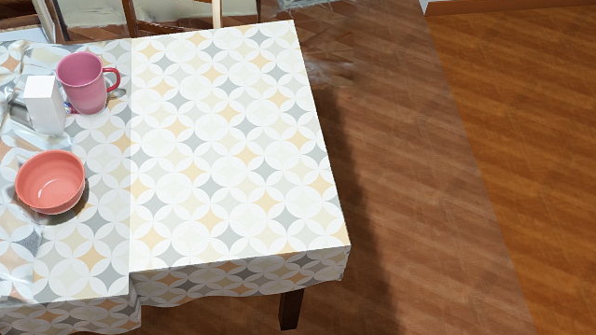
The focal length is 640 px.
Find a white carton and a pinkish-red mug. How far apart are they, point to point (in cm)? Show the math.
White carton: pixel (45, 105), depth ≈ 165.2 cm
Pinkish-red mug: pixel (74, 68), depth ≈ 176.7 cm
Difference across the image ≈ 11.7 cm
Depth difference = 176.7 − 165.2 = 11.5 cm
Distance = √(difference across the image² + depth difference²) = √(11.7² + 11.5²) = 16.4 cm
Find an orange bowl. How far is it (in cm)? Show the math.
Location: (55, 174)
Edges: (15, 181), (84, 181)
Span in the image = 84 − 15 = 69 px
Actual span ≈ 17.4 cm
Depth = focal length × actual span / span in the image = 640 × 17.4 / 69 = 161.4 cm
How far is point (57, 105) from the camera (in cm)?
168.9
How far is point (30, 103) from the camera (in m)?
1.64
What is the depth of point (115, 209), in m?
1.63
